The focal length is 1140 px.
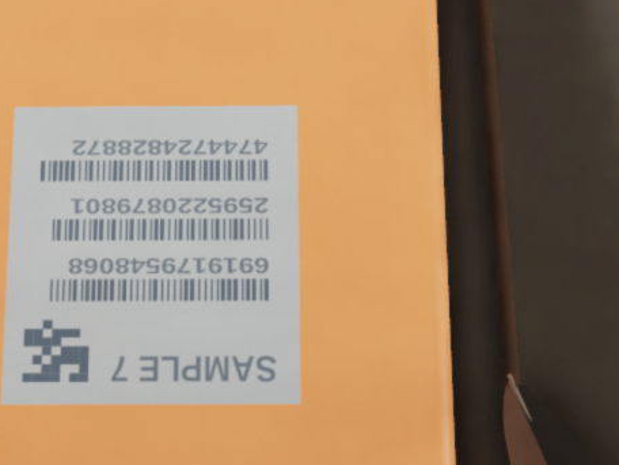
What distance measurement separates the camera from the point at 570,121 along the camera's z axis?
0.503 ft

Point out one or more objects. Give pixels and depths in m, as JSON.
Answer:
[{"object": "phone", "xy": [219, 60], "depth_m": 0.153}]

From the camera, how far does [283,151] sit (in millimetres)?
152

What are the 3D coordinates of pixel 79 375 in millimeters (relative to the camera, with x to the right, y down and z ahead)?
(-29, 18, 146)

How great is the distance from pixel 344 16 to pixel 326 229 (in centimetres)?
2.9

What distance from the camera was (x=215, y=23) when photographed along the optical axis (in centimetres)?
15.4

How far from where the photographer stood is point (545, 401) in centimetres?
14.7

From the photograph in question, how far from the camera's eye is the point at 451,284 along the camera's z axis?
15.9cm

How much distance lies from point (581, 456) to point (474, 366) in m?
0.04

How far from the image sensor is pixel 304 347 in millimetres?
148

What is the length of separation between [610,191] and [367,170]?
0.03 m

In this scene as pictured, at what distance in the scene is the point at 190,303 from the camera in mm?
148

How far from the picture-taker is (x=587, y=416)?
0.15 m

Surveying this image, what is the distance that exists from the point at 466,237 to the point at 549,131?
0.73 inches

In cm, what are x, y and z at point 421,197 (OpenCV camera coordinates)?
(1.5, -0.5, 15.1)
